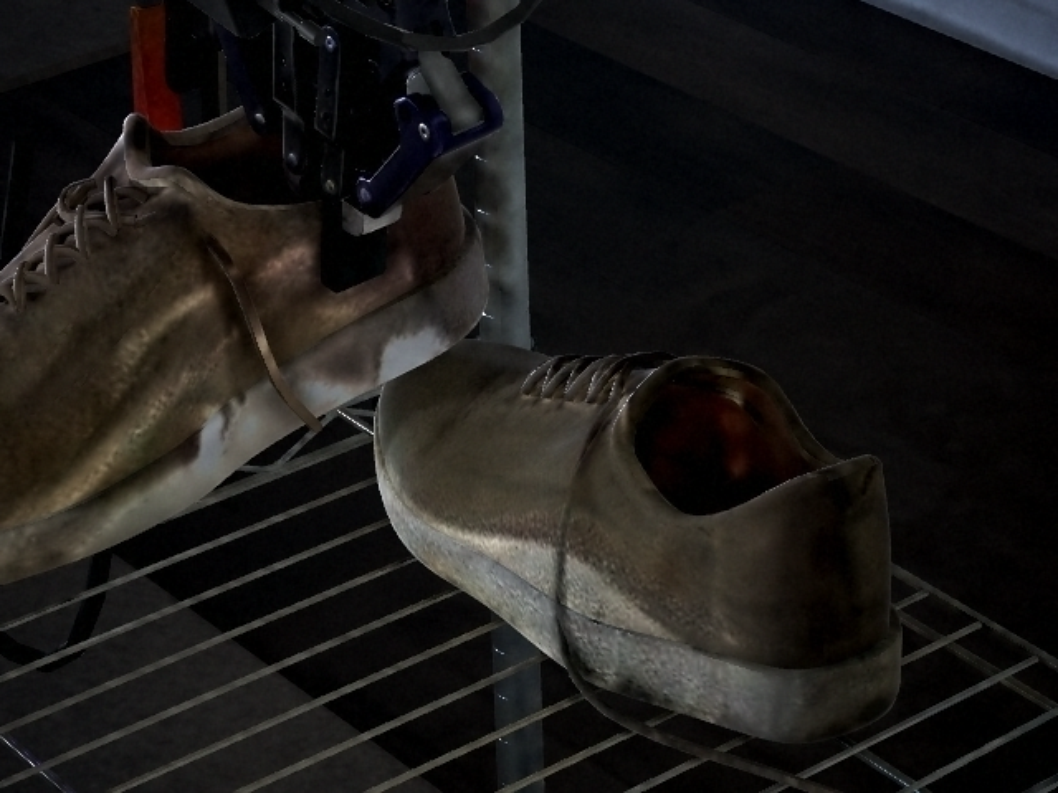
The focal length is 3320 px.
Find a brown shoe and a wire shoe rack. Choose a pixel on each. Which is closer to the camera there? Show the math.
Brown shoe: pixel (632, 498), depth ≈ 122.0 cm
Wire shoe rack: pixel (524, 732), depth ≈ 157.4 cm
Compare the depths: 122.0 < 157.4
Closer to the camera: brown shoe
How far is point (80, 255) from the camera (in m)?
1.085
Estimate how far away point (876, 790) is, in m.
2.177
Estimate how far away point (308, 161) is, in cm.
110.0
